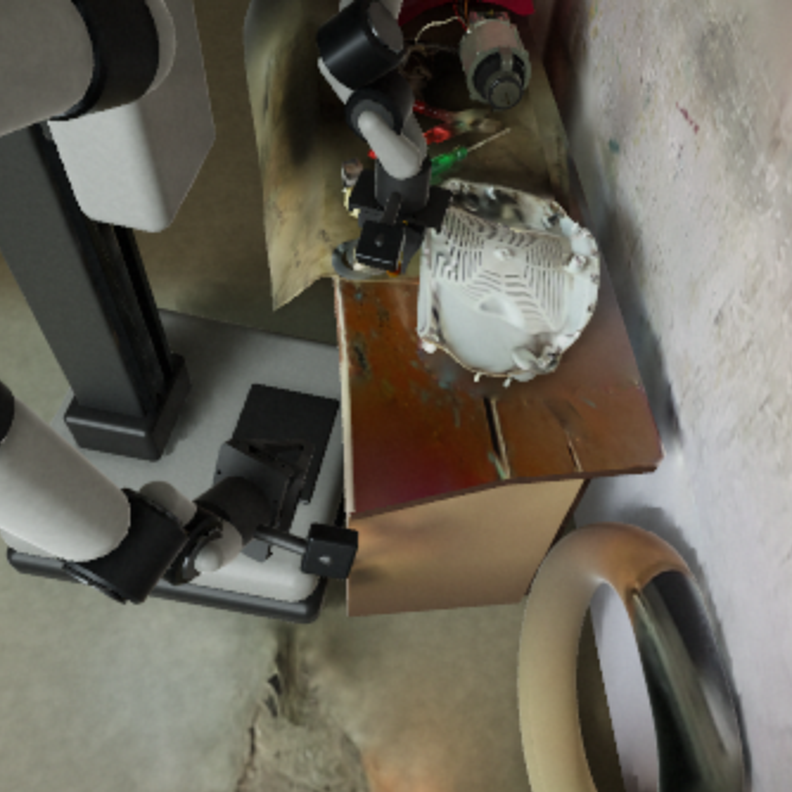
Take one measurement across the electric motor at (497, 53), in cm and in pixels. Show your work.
Physical size ≈ 10.1 cm
Opposite edges: (462, 63), (523, 47)
Apparent size = √((523 − 462)² + (63 − 47)²) = 63 px
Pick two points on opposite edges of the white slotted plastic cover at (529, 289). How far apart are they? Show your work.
Physical size ≈ 22.5 cm
Opposite edges: (420, 271), (595, 301)
Apparent size = √((595 − 420)² + (301 − 271)²) = 178 px
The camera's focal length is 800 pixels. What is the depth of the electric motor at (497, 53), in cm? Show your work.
Depth = focal length × physical size / apparent size = 800 × 10.1 / 63 = 128.3 cm
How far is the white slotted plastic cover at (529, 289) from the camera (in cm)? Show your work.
Depth = focal length × physical size / apparent size = 800 × 22.5 / 178 = 101.1 cm
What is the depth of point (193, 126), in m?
0.818
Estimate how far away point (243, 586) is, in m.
1.195
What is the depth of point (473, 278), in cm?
101.4
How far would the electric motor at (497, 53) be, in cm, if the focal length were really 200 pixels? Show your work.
Depth = focal length × physical size / apparent size = 200 × 10.1 / 63 = 32.1 cm
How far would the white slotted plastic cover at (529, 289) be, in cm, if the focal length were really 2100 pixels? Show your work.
Depth = focal length × physical size / apparent size = 2100 × 22.5 / 178 = 265.4 cm
